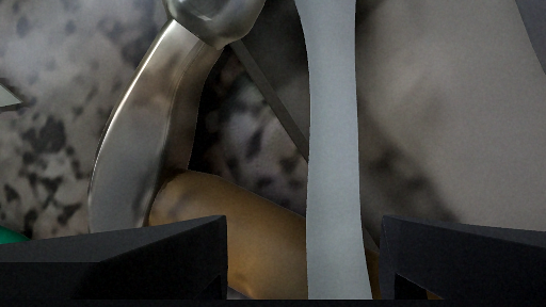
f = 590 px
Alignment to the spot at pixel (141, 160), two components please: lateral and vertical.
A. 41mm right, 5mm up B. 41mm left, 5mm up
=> B. 41mm left, 5mm up
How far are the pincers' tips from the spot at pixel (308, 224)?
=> 24mm
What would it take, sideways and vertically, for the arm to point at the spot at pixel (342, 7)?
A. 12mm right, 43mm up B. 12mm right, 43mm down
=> A. 12mm right, 43mm up
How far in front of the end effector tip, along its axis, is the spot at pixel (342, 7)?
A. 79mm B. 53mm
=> B. 53mm
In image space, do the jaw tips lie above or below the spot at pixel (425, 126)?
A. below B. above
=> A. below
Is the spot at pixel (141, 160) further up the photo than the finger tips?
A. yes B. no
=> A. yes
